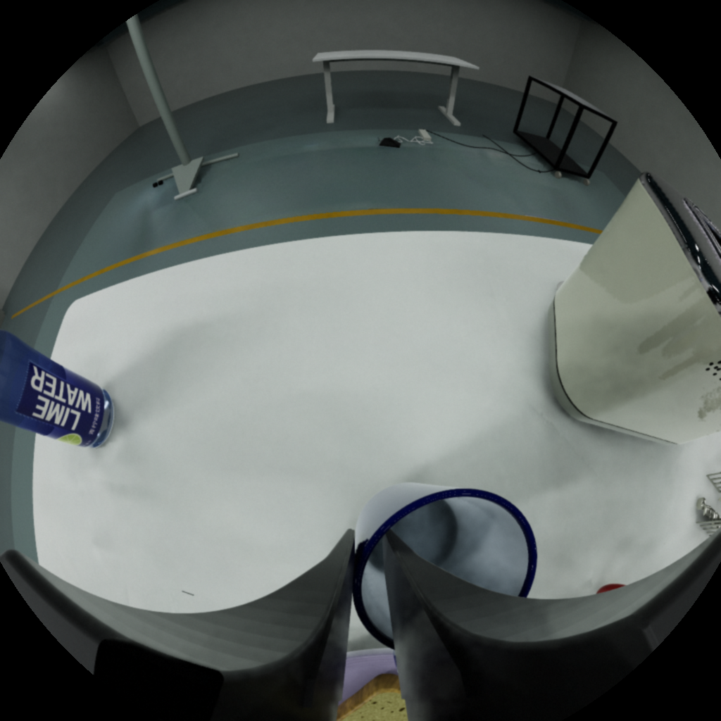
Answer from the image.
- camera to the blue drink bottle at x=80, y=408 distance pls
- about 172 mm
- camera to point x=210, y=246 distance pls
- about 1413 mm
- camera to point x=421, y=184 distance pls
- about 1585 mm
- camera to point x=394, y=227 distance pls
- about 1407 mm
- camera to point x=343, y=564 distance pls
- about 62 mm
